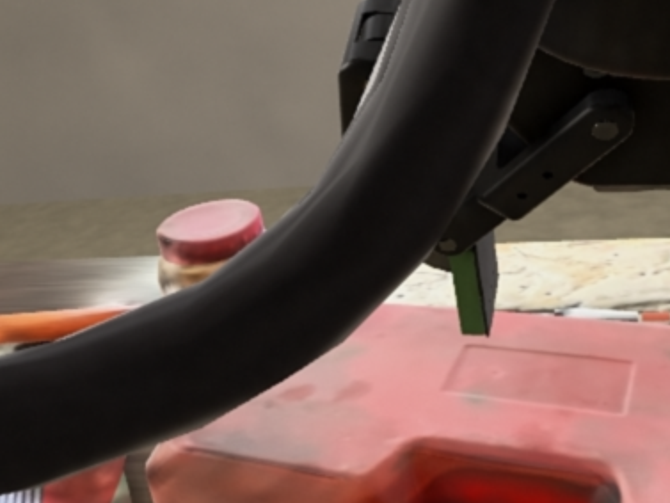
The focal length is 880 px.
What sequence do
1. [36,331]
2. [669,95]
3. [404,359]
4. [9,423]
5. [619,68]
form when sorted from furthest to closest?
[36,331] → [404,359] → [669,95] → [619,68] → [9,423]

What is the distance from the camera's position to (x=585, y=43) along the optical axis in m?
0.153

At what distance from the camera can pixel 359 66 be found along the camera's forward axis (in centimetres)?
19.1

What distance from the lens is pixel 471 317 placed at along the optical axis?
25.7cm

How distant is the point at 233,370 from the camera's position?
0.412 feet

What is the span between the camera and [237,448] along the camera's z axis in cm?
58.9

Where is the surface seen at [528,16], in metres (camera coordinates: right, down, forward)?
(0.027, -0.033, 0.123)

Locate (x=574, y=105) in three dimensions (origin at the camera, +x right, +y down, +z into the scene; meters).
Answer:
(0.052, -0.032, 0.192)

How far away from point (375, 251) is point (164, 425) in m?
0.039

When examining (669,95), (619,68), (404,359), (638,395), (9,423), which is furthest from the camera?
(404,359)

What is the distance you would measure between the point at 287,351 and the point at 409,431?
18.44 inches

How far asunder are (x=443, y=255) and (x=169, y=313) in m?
0.119

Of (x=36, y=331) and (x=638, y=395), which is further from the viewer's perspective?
(x=36, y=331)

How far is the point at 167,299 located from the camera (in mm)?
132

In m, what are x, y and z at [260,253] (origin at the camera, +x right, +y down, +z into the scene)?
(-0.011, 0.000, 0.131)

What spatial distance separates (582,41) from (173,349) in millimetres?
88

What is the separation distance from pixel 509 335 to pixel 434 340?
56 mm

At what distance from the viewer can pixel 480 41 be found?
0.401 feet

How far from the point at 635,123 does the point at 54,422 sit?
13.6 centimetres

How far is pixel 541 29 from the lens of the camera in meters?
0.127

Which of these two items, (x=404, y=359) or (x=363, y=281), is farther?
(x=404, y=359)

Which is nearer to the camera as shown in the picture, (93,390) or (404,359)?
(93,390)

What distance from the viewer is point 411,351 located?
0.668 metres
